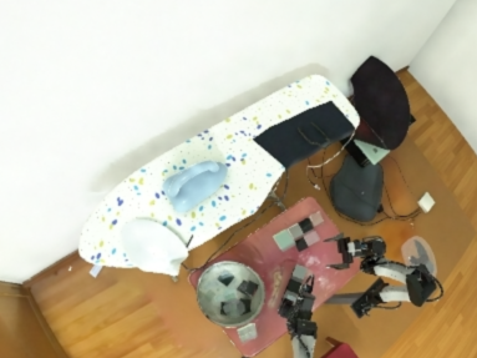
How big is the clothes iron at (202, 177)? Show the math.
Actual size ≈ 21.4 cm
Edge pixels: (169, 200), (224, 163)
Size in pixels = √((224 − 169)² + (200 − 163)²) = 66 px
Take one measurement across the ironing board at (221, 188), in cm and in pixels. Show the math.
Actual size ≈ 34.2 cm
Edge pixels: (189, 139), (242, 219)
Size in pixels = √((242 − 189)² + (219 − 139)²) = 96 px
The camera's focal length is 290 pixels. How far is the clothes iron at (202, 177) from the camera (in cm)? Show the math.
Depth = focal length × actual size / size in pixels = 290 × 21.4 / 66 = 94.0 cm
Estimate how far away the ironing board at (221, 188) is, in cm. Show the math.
Depth = focal length × actual size / size in pixels = 290 × 34.2 / 96 = 103.3 cm
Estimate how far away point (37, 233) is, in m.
1.089
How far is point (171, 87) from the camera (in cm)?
93.9
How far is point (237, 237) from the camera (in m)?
1.774
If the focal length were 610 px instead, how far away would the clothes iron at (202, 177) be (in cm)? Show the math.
Depth = focal length × actual size / size in pixels = 610 × 21.4 / 66 = 197.8 cm
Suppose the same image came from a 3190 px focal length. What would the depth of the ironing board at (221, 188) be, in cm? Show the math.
Depth = focal length × actual size / size in pixels = 3190 × 34.2 / 96 = 1136.4 cm
